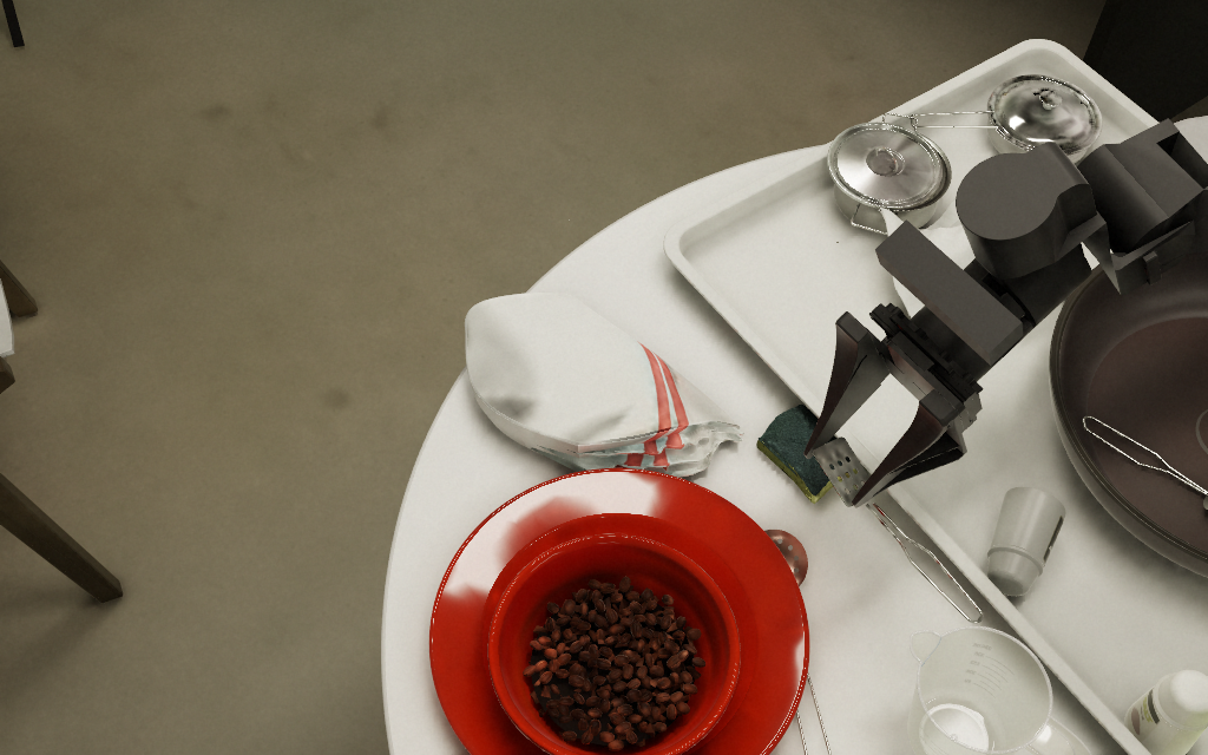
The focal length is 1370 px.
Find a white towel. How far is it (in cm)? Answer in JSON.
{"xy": [557, 353], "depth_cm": 103.6}
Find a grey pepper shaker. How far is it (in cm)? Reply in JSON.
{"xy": [1024, 520], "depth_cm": 96.3}
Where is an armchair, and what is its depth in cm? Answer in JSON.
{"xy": [78, 563], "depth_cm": 165.7}
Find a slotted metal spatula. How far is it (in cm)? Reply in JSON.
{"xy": [821, 454], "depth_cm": 91.5}
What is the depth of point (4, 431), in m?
1.899
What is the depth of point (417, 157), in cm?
221.6
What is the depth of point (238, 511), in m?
1.834
